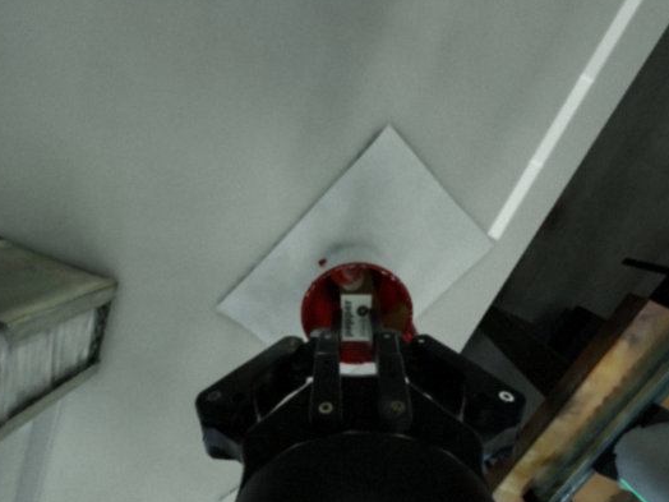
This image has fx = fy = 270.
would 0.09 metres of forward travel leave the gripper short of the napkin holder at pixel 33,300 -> Nope
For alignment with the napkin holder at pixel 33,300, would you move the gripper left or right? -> left
